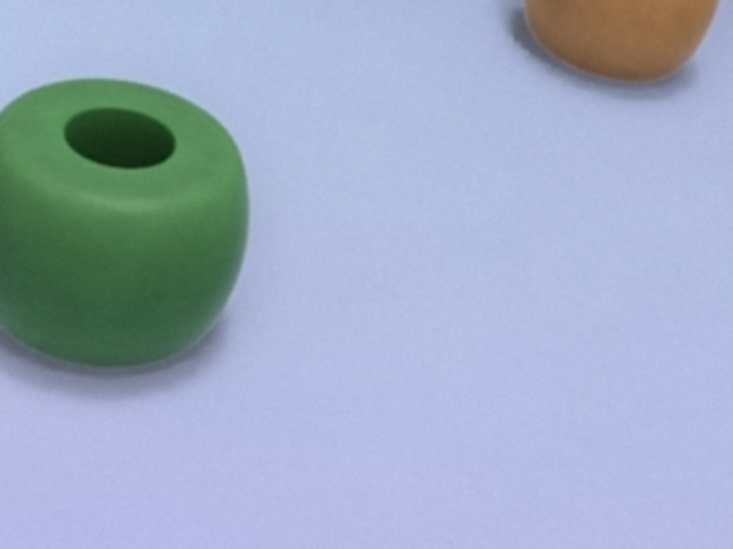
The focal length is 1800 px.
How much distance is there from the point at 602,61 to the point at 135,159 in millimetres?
87

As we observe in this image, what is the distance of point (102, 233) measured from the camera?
0.175 meters

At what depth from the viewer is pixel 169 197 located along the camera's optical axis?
17.7 cm

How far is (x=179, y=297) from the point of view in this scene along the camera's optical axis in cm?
18.1

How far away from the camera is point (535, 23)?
10.19 inches

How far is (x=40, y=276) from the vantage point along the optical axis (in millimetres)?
178

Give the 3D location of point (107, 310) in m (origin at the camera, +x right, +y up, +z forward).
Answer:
(-0.025, -0.004, 0.179)

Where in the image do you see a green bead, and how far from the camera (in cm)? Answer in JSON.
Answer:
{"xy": [71, 167], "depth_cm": 17.8}

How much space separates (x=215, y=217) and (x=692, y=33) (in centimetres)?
10.0

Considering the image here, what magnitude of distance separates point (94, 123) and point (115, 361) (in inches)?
0.96

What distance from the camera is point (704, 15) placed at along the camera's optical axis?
9.99 inches

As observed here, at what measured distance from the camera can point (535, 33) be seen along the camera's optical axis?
0.854 feet

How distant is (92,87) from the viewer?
0.190 m

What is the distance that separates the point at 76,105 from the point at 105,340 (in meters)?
0.024

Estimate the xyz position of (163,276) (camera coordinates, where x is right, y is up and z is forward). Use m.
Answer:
(-0.020, 0.000, 0.179)
